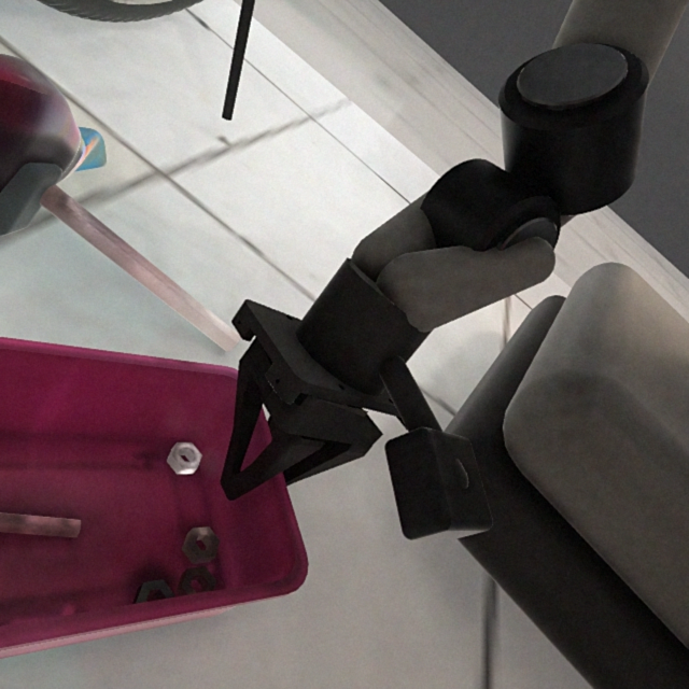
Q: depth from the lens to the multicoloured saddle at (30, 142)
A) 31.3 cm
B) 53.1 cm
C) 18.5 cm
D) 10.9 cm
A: A)
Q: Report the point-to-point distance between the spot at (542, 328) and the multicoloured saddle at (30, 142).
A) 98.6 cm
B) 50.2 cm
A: B)
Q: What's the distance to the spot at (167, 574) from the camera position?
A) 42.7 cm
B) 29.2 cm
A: B)
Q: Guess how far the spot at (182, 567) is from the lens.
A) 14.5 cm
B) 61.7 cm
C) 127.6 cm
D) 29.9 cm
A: D)
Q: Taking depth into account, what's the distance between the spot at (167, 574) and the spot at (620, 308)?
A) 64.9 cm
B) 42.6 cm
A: B)
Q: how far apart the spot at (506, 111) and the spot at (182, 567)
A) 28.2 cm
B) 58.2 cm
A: A)
